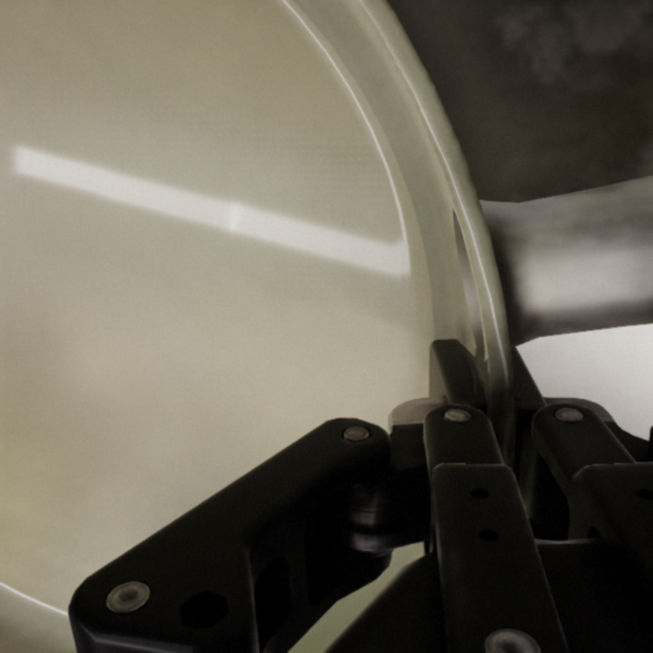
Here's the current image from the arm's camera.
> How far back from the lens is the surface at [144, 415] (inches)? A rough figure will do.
9 inches
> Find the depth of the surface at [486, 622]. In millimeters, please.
72 millimeters
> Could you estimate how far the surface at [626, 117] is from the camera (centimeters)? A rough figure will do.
18 centimeters
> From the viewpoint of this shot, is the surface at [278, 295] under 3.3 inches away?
No
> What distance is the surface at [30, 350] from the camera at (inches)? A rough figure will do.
9 inches
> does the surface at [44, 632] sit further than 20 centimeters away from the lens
Yes
